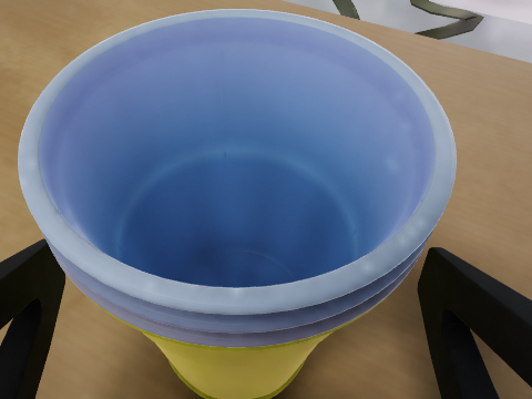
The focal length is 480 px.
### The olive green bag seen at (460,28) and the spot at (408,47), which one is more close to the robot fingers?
the spot at (408,47)

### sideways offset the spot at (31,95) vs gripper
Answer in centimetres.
left: 10.3 centimetres

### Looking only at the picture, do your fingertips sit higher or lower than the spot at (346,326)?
higher

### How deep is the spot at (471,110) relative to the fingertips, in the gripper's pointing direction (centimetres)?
12.0 centimetres

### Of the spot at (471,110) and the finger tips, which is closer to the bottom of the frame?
the finger tips

